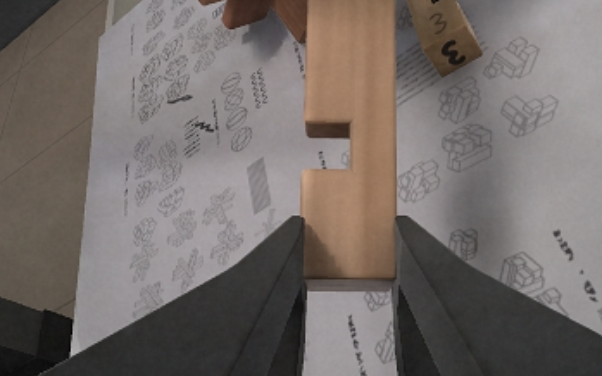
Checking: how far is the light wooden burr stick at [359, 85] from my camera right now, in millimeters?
119 mm
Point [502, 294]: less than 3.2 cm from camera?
no
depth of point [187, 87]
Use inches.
14.3 in
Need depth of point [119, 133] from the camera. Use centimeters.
38.7 cm
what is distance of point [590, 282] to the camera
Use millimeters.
163 mm
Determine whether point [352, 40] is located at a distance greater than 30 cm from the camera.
no
